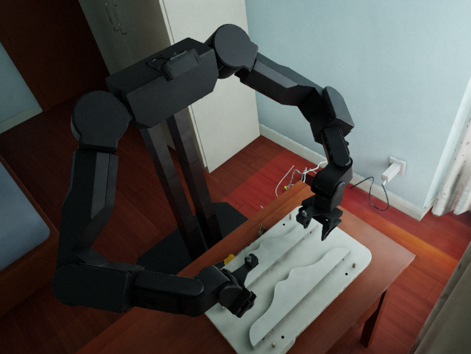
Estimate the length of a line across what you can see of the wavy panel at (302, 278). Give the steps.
Actual size ≈ 35.2 cm
Edges: (249, 332), (334, 247)
Apparent size = √((334 - 249)² + (332 - 247)²) = 120 px
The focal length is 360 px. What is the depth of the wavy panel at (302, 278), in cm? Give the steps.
Depth = focal length · actual size / apparent size = 360 · 35.2 / 120 = 105.6 cm
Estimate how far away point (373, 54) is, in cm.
164.4
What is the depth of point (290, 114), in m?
2.344
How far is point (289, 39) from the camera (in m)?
1.979
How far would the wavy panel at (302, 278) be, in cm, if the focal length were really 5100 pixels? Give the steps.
Depth = focal length · actual size / apparent size = 5100 · 35.2 / 120 = 1496.0 cm
